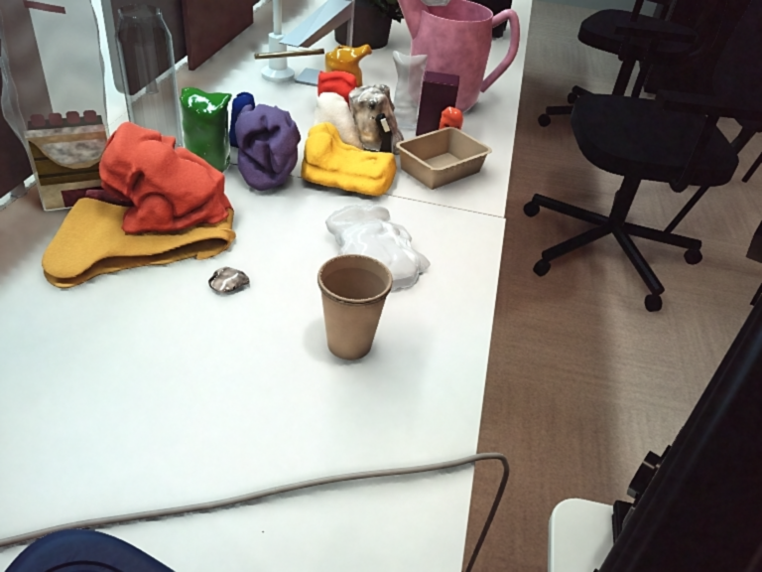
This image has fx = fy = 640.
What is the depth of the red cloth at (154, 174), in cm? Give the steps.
Real size ≈ 14.8 cm
Opposite edges: (101, 184), (212, 165)
Apparent size = √((212 - 101)² + (184 - 165)²) = 113 px
Depth = focal length · real size / apparent size = 640 · 14.8 / 113 = 83.8 cm
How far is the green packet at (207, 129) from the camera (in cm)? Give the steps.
Real size ≈ 6.8 cm
Opposite edges: (182, 129), (227, 130)
Apparent size = √((227 - 182)² + (130 - 129)²) = 45 px
Depth = focal length · real size / apparent size = 640 · 6.8 / 45 = 96.7 cm
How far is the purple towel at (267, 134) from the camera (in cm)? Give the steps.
Real size ≈ 12.7 cm
Opposite edges: (266, 105), (271, 188)
Apparent size = √((271 - 266)² + (188 - 105)²) = 83 px
Depth = focal length · real size / apparent size = 640 · 12.7 / 83 = 97.9 cm
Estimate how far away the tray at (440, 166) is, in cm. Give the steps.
Real size ≈ 14.9 cm
Opposite edges: (402, 169), (485, 144)
Apparent size = √((485 - 402)² + (169 - 144)²) = 87 px
Depth = focal length · real size / apparent size = 640 · 14.9 / 87 = 109.6 cm
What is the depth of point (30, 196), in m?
0.932
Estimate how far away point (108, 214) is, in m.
0.868
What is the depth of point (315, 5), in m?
1.741
